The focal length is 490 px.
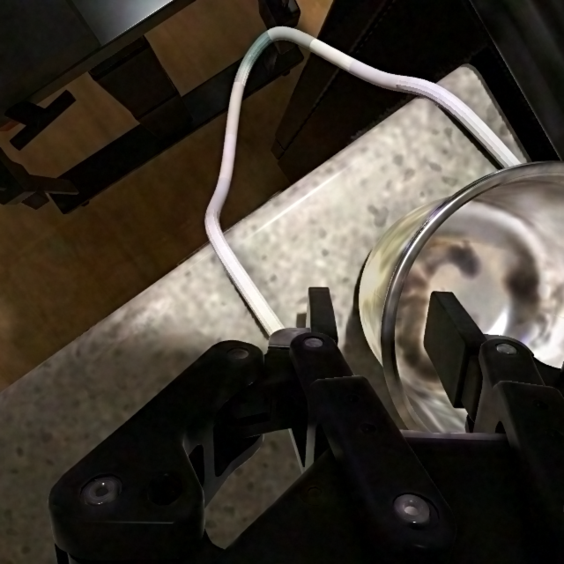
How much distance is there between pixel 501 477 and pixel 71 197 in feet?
3.454

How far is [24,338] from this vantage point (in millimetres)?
1120

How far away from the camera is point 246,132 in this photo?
1.102 m

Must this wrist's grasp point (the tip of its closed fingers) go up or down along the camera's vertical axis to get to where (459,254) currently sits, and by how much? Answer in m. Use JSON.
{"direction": "up", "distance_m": 0.024}

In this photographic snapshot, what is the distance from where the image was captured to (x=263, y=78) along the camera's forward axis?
39.72 inches

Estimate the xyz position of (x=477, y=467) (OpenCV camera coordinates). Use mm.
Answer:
(35, 33, 89)

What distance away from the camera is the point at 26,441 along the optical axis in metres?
0.230

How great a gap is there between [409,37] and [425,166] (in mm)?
93

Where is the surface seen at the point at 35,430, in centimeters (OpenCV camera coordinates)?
(-11.4, 6.9, 23.0)

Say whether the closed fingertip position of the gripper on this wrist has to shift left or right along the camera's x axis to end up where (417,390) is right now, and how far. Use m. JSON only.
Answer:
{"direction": "right", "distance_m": 0.027}

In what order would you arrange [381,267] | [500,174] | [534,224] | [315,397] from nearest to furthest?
[315,397], [500,174], [381,267], [534,224]

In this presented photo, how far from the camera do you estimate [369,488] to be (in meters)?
0.075

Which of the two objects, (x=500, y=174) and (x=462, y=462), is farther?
(x=500, y=174)

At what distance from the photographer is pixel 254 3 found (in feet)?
3.505

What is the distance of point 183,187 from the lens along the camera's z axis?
3.630 feet

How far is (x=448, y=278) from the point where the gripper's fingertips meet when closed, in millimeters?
80

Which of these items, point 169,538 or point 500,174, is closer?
point 169,538

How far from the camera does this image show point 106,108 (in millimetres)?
1071

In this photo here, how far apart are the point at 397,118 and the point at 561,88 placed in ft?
0.217

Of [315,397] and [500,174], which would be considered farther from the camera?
[500,174]

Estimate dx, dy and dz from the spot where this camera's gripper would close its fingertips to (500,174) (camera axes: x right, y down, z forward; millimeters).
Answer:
(33, -44, -22)

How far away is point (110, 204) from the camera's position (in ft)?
3.601

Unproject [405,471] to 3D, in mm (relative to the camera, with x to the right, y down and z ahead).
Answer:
(20, 30, 78)

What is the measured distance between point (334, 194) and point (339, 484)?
0.161 m

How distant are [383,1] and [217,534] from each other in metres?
0.300

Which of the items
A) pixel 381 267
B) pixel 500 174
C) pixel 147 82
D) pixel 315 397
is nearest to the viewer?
pixel 315 397

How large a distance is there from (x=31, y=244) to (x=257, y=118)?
574mm
